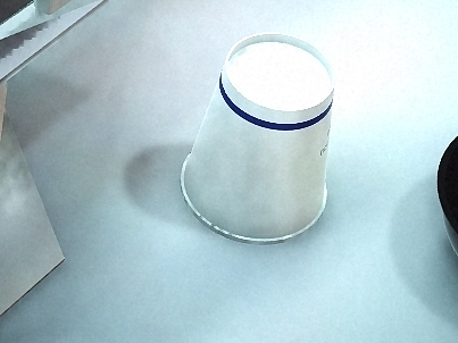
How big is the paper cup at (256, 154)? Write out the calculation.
Actual size ≈ 10.9 cm
Opposite edges: (247, 244), (270, 31)
Size in pixels = √((270 - 247)² + (244 - 31)²) = 214 px
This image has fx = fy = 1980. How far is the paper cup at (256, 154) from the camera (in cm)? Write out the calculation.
Depth = focal length × actual size / size in pixels = 1980 × 10.9 / 214 = 100.9 cm
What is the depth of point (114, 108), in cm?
106.3
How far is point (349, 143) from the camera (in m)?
1.071
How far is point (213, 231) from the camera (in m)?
1.013
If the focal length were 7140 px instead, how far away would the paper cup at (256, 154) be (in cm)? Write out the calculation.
Depth = focal length × actual size / size in pixels = 7140 × 10.9 / 214 = 363.7 cm
